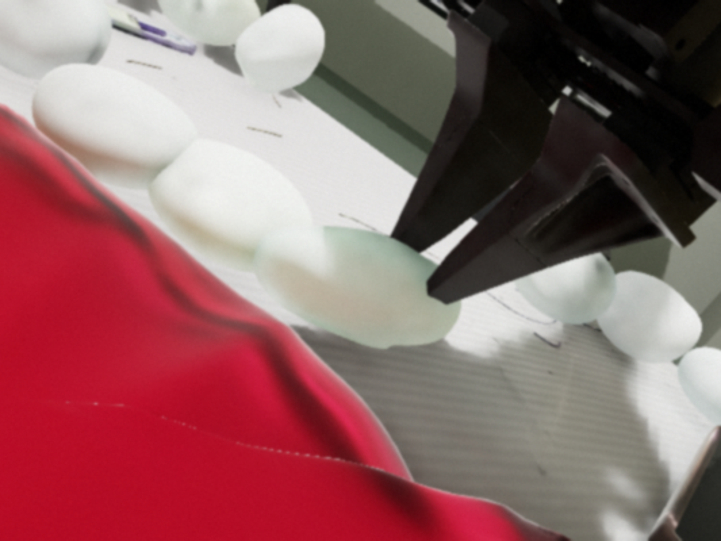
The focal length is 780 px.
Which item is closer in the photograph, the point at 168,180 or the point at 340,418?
the point at 340,418

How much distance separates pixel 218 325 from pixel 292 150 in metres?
0.252

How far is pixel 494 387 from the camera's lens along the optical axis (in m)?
0.324

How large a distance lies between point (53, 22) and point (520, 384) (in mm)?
237

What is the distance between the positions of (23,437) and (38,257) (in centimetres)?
5.1

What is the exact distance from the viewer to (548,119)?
266 mm

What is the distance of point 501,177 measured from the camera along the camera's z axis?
0.882ft

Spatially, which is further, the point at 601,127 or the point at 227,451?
the point at 601,127

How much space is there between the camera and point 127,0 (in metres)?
0.490

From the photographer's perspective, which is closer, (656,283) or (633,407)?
(633,407)

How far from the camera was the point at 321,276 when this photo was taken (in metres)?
0.240

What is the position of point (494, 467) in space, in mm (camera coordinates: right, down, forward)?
(46, 68, 271)

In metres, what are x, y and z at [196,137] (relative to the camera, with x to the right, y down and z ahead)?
(-0.059, -0.048, 0.285)

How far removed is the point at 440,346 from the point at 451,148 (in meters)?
0.103

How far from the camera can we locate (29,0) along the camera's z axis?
29.0 centimetres

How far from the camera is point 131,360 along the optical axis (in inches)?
5.83

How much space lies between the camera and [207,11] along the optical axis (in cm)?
47.4

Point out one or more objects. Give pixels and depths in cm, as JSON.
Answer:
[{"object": "white cotton ball", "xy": [363, 303], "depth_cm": 24.0}]
